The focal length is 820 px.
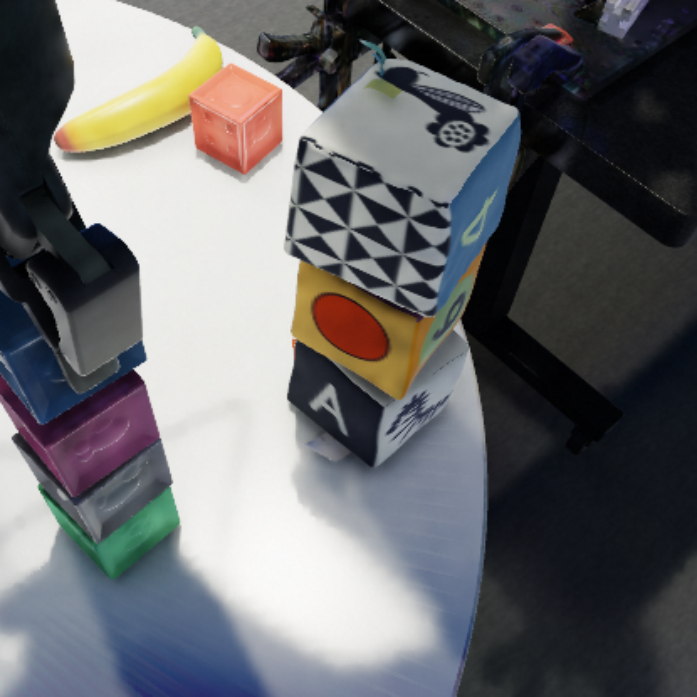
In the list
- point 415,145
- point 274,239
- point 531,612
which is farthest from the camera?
point 531,612

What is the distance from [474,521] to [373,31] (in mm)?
522

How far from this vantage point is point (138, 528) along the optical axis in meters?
0.47

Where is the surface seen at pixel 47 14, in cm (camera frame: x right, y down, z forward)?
(-8.2, -9.1, 23.1)

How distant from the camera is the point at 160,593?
1.573 ft

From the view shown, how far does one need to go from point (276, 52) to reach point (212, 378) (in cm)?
38.7

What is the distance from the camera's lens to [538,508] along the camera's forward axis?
134.3cm

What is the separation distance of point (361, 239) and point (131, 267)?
0.16 m

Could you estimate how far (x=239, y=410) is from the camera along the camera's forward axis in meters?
0.56

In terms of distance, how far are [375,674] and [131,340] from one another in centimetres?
27.1

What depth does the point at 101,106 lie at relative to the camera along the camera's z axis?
678 millimetres

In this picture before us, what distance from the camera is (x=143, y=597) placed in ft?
1.57

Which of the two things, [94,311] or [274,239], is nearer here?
[94,311]

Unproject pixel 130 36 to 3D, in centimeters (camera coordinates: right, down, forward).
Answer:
(-20.3, -28.9, 78.6)

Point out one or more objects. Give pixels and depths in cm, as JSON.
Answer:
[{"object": "green cube", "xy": [123, 545], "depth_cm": 47.1}, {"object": "black-and-white toy cube", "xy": [437, 190], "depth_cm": 35.5}, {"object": "red-orange cube", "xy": [229, 108], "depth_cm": 66.1}, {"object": "yellow banana", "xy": [121, 120], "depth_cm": 67.7}, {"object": "grey cube", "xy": [153, 476], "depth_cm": 45.0}]

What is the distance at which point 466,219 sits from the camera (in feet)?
1.23

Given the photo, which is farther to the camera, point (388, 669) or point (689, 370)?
point (689, 370)

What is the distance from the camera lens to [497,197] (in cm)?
41.4
